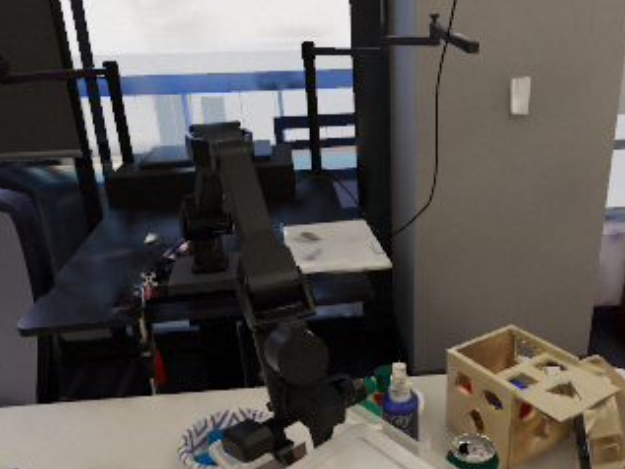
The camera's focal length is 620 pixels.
Say whether the white slab @ (347, 251) is located less than 1000 mm from the camera that shot this.
No
Say the depth of the wooden shape sorter @ (478, 369).
846 mm
Would you say the surface at (221, 207) sits under 600 mm away from the camera?
No
Now determine: the surface at (484, 211) or the surface at (223, 274), which is farther from the camera?
The surface at (484, 211)
Which one is more in the foreground, the surface at (411, 316) or the surface at (294, 245)?
The surface at (294, 245)
The surface at (150, 365) is how far from the camera?
1087 mm
